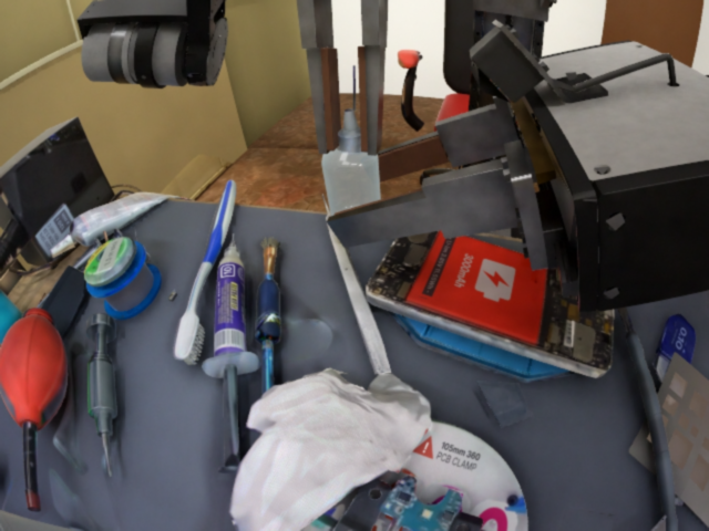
- the light blue holder near (481,353) camera distance: 16 cm
- depth of the purple syringe near (226,353): 16 cm
- the blue screen opener near (677,330)/the teal circuit board near (411,514) closer to camera: the teal circuit board
